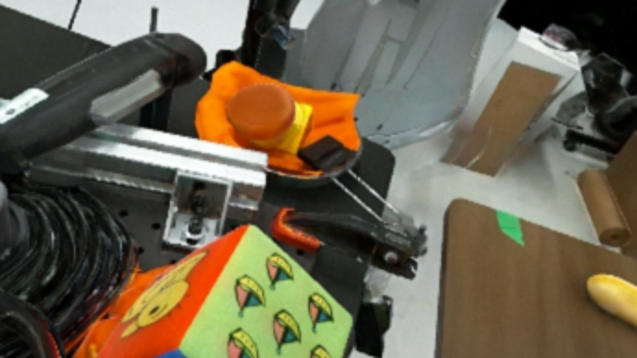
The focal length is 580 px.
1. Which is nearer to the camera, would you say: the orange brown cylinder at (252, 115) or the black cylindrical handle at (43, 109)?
Closer: the black cylindrical handle
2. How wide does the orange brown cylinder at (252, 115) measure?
Something like 5.8 cm.
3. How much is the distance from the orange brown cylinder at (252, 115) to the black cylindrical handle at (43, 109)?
17.4 cm
